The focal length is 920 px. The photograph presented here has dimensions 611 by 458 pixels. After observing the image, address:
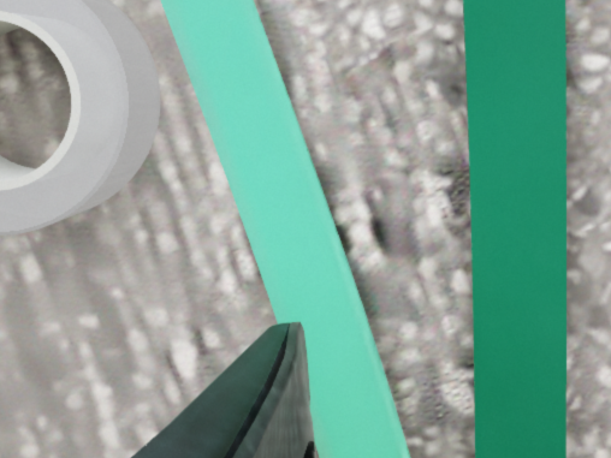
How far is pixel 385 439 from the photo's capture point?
0.155m

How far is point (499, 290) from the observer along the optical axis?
15.2 cm

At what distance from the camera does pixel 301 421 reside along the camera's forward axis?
0.086m

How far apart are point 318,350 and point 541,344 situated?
0.038 m

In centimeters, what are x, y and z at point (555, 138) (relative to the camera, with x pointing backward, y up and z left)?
(-14.3, 1.4, -4.0)

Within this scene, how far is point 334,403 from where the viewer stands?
15.7cm

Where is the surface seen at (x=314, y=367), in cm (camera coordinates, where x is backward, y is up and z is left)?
(-15.8, -2.3, -0.2)

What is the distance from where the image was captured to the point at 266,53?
0.154 m

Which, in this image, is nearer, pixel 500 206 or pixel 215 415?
pixel 215 415

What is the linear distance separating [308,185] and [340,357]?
2.9cm

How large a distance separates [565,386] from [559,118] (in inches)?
1.85

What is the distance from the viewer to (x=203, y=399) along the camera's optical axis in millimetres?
78

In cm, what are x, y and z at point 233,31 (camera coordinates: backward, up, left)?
(-15.5, 3.3, 1.2)

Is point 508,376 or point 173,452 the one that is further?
point 508,376

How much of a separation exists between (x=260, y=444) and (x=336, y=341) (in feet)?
0.287

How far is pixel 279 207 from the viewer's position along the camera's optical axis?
0.158 metres

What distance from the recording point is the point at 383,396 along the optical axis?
15.5 cm

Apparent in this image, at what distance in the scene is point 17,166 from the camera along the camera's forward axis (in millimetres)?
163

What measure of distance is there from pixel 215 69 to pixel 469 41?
4.5cm

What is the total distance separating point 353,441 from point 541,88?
0.217 feet

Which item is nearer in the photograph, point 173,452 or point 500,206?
point 173,452
